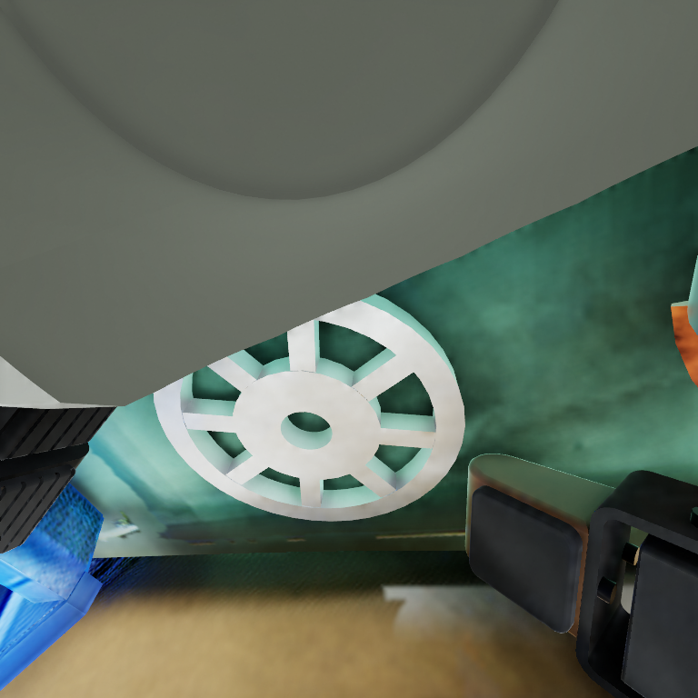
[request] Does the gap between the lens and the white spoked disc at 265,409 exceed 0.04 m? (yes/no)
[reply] Yes.
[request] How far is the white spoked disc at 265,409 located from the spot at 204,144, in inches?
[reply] My estimate is 2.1 in.
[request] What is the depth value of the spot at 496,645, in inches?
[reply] The depth is 3.3 in.
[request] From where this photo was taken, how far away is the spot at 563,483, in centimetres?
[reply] I'd estimate 7.6 cm.
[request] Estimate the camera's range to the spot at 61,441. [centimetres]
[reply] That's 6.4 cm.
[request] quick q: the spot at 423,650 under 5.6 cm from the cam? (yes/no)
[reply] No.
